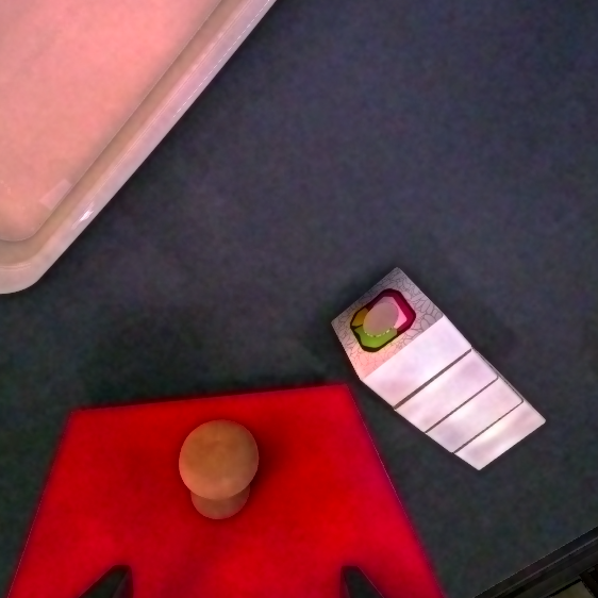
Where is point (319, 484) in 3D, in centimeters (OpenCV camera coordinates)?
(0.6, 6.3, 14.3)

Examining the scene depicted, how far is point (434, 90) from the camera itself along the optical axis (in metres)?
0.138

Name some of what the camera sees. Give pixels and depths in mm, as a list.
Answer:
- white block (425, 413): 168 mm
- white small box (392, 331): 154 mm

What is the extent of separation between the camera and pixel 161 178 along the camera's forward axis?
5.20 inches

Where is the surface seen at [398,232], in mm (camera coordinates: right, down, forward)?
(40, -28, 165)

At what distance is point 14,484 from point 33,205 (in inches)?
5.68

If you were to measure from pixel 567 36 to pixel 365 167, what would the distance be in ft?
0.266

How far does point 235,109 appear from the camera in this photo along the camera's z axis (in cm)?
12.6

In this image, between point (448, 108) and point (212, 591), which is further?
point (448, 108)

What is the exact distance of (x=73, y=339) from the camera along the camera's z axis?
0.515 ft

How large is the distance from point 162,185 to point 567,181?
0.163 metres

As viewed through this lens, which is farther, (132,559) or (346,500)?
(346,500)

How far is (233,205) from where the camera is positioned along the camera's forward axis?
0.143 meters

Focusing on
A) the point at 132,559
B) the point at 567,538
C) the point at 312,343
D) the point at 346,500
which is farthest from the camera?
the point at 567,538

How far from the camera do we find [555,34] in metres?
0.138

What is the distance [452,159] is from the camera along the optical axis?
0.153 meters

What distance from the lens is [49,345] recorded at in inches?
6.13

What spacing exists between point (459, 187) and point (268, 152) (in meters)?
0.078
